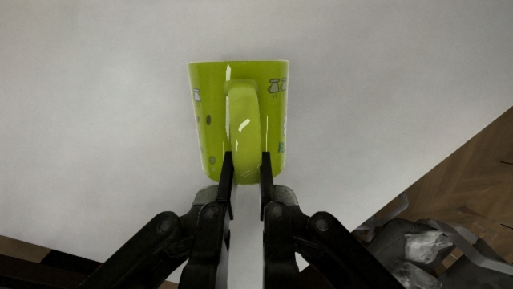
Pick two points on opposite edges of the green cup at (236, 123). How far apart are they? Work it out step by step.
True size ≈ 7.5 cm
Edge pixels: (195, 123), (286, 123)
Apparent size = 286 − 195 = 91 px
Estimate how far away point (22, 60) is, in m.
0.182
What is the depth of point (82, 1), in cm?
16.7
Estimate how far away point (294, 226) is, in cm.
8.2
